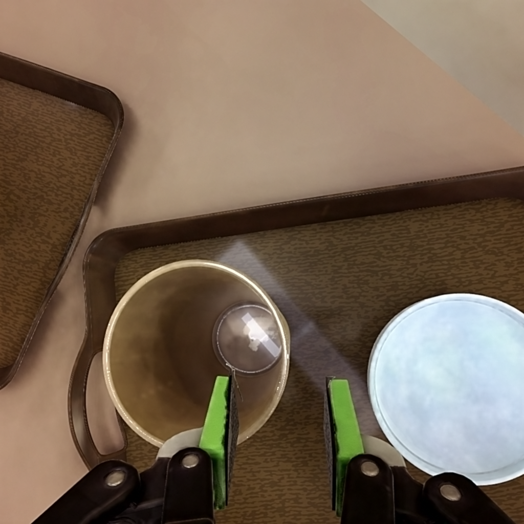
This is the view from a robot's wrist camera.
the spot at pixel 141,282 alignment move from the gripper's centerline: Left 6.8 centimetres and up 2.9 centimetres
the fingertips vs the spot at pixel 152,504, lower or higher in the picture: Higher
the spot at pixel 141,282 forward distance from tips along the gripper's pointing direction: 4.8 centimetres
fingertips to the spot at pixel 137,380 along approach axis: 4.8 centimetres
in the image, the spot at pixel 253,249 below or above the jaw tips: Above
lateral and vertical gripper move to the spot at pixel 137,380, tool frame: Left 7.5 centimetres and down 2.6 centimetres
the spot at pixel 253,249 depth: 35.5 centimetres
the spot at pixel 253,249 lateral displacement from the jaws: Left 2.8 centimetres
